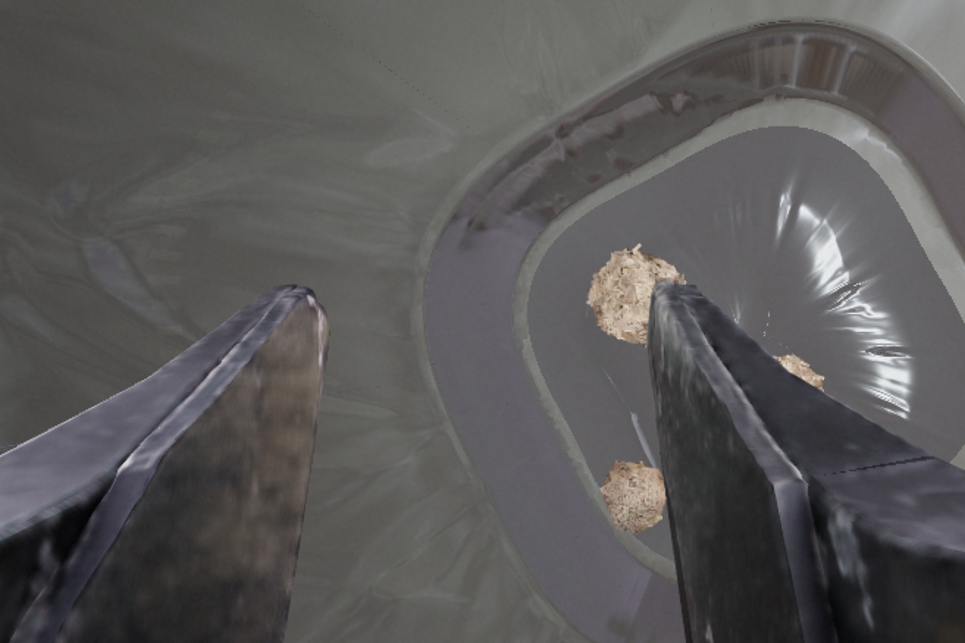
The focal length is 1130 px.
The lateral offset of the spot at (636, 260) from the gripper fingertips is 48 millimeters to the right.
Distance from the fingertips to the spot at (660, 275): 276 millimeters.
The fingertips would come level with the spot at (636, 260) after a forward move of 156 millimeters.
